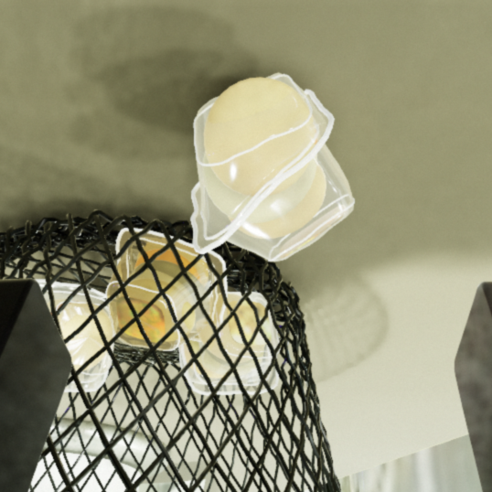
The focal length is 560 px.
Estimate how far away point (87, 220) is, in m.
0.17
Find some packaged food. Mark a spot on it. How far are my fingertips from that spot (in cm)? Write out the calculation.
Where the fingertips would meet: at (261, 293), depth ≈ 9.2 cm
Packaged food: at (250, 181), depth ≈ 11.6 cm
Forward = object depth − fingertip depth = 11.6 − 9.2 = 2.4 cm
Right of the fingertips ≈ -0.4 cm
Down from the fingertips ≈ -2.2 cm
Total distance = √(forward² + right² + down²) = √(2.4² + (-0.4)² + (-2.2)²) = 3.3 cm
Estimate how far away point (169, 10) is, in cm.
11.9
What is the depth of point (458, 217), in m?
0.18
